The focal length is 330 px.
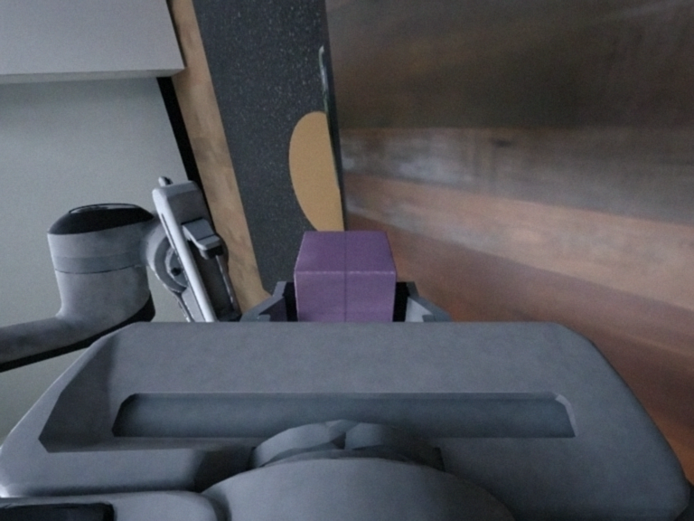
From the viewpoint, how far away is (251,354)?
123 mm

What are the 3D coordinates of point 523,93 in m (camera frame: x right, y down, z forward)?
(0.118, -0.111, 0.218)

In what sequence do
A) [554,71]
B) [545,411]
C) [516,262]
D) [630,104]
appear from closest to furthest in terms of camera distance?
[545,411], [630,104], [554,71], [516,262]

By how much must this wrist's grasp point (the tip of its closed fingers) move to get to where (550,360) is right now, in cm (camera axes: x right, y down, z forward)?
(7.6, 1.9, -7.3)

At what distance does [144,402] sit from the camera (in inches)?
4.23

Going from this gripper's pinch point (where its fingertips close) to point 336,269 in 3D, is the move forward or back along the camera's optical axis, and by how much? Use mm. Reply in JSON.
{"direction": "back", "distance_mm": 36}

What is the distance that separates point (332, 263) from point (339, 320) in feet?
0.10

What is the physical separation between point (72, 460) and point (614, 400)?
0.512 ft

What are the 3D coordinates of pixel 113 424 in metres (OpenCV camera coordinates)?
(-0.070, 0.049, 0.098)

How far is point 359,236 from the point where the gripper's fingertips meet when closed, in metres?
0.03

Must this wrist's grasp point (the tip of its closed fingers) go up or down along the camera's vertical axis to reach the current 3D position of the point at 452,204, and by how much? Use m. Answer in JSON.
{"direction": "up", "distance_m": 0.067}

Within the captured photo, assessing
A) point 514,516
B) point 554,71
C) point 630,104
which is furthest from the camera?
point 554,71

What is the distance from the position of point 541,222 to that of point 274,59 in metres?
1.70

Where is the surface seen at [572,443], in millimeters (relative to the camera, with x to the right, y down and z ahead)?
(64, 52, 93)

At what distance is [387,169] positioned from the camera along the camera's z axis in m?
0.34

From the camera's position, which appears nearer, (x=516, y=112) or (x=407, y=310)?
(x=407, y=310)

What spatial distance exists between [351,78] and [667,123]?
0.25 meters

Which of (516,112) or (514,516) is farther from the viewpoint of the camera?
(516,112)

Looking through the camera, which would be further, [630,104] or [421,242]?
[421,242]

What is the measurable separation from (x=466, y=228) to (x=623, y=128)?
12.4cm

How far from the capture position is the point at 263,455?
0.279 ft

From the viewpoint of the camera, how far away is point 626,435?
0.10m

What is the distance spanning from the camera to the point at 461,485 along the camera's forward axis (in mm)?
65

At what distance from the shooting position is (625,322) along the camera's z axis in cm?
22.0

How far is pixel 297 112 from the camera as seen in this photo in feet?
5.16

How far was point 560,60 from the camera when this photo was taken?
0.20m
